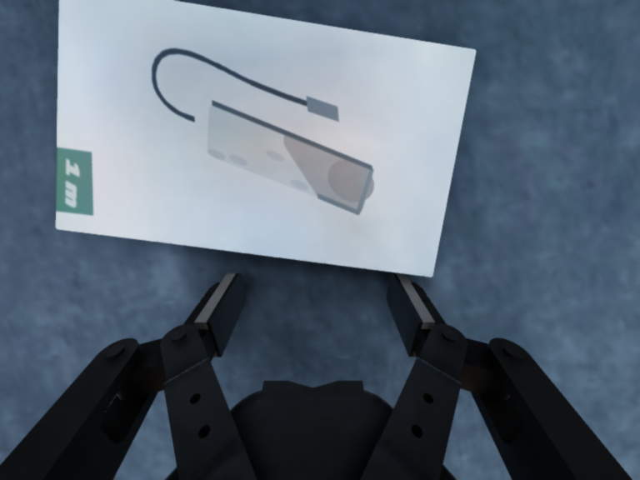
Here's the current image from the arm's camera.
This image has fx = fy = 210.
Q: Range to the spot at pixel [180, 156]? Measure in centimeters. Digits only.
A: 9.9
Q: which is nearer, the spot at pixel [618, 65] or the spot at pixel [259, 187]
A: spot at pixel [259, 187]
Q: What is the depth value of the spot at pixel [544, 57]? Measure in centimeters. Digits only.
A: 12.0
